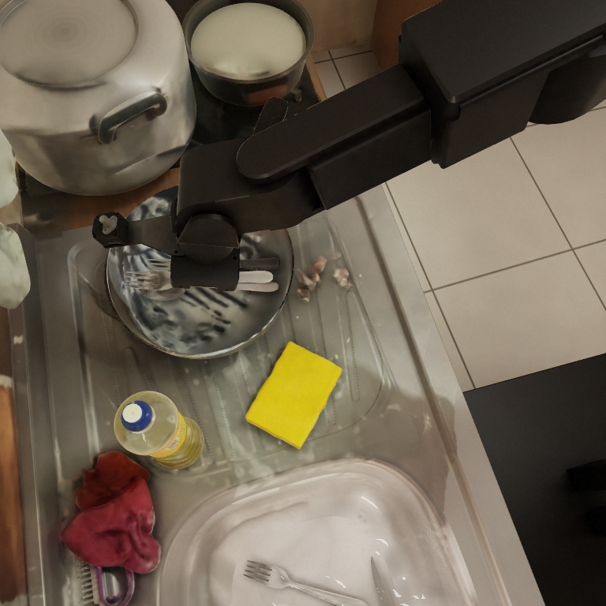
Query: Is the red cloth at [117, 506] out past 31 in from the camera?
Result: no
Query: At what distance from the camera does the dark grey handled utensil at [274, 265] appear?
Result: Looks like 27.5 in.
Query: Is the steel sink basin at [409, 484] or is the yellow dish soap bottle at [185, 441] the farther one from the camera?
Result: The steel sink basin is more distant.
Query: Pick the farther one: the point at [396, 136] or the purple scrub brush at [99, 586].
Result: It's the purple scrub brush at [99, 586].
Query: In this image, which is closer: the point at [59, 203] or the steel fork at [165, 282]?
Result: Closer: the steel fork at [165, 282]
